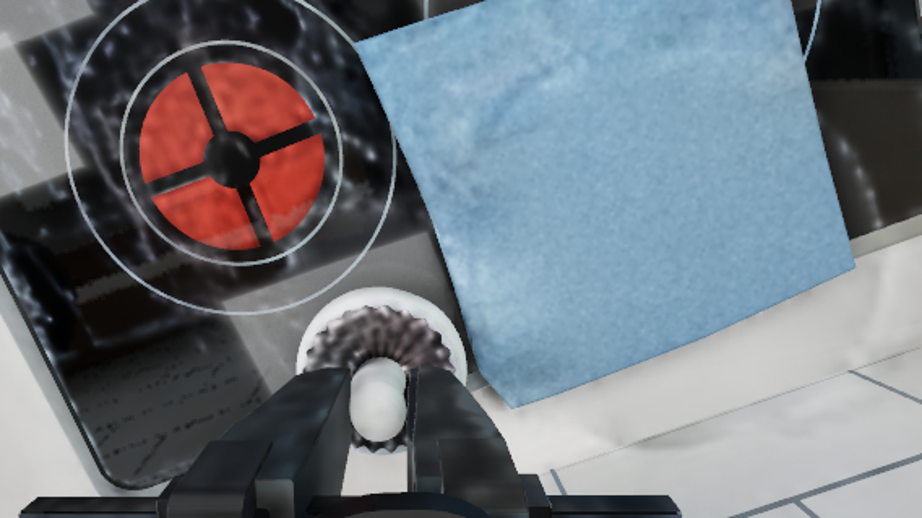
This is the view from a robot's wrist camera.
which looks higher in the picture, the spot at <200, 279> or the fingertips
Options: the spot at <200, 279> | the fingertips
the spot at <200, 279>
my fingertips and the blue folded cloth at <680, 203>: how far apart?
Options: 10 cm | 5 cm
10 cm
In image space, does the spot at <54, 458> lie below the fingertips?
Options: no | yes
yes
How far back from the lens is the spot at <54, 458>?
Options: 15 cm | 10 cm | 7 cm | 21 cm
15 cm
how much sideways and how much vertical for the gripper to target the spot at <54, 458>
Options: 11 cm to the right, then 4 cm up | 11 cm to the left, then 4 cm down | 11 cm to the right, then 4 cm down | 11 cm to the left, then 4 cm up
11 cm to the left, then 4 cm down
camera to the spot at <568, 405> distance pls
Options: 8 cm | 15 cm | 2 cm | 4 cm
15 cm
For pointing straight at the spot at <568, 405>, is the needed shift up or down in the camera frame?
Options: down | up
down
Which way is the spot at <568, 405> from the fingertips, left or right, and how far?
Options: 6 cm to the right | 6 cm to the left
6 cm to the right
